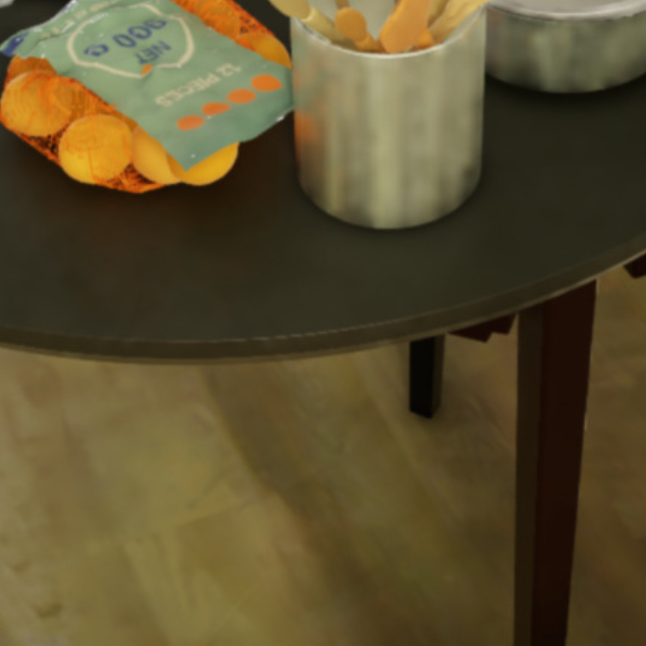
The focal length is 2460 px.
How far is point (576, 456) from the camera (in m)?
1.872
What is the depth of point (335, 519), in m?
2.452
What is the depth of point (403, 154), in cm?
165.6
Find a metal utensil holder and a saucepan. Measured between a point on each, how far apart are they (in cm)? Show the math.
Metal utensil holder: pixel (377, 172), depth: about 166.8 cm
Saucepan: pixel (612, 41), depth: about 175.5 cm
Gap in the image plane: about 19.8 cm
Depth gap = 175.5 - 166.8 = 8.7 cm
Total distance = sqrt(gap in the image plane^2 + depth gap^2) = sqrt(19.8^2 + 8.7^2) = 21.6 cm
